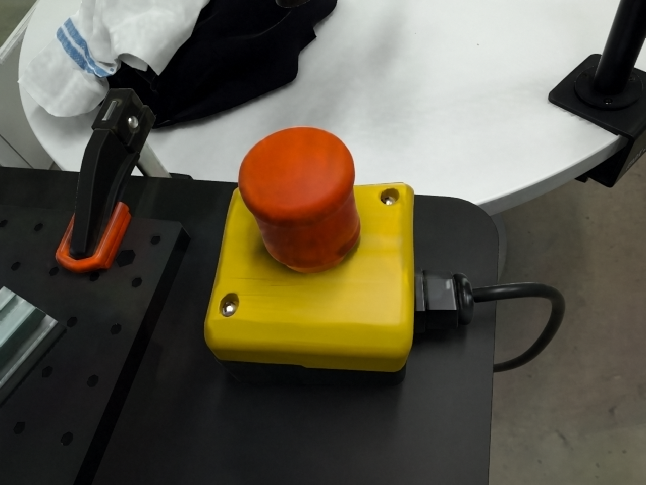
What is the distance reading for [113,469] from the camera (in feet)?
0.72

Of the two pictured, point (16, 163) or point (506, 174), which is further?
point (16, 163)

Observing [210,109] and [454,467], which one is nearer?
[454,467]

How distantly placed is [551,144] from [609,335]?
0.76 m

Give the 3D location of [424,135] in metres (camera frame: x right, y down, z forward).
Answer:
(0.095, -0.101, 0.474)

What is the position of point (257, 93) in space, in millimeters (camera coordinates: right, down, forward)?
(-70, -158, 535)

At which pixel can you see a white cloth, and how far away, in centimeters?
[141, 33], 46.6 centimeters

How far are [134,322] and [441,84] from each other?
15.40 inches

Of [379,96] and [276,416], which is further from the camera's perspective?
[379,96]

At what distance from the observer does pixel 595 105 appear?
1.456 feet

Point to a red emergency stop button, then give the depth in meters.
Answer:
(314, 163), 0.154 meters

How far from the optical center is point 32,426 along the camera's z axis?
0.730ft

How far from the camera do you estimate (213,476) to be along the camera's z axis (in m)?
0.21

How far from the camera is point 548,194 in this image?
4.064ft

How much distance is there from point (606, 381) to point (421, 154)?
78.3cm

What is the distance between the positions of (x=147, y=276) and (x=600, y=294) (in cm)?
107.7

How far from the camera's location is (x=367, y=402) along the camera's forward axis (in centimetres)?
21.5

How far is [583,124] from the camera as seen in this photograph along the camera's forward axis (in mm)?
448

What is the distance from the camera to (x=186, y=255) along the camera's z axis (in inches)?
10.74
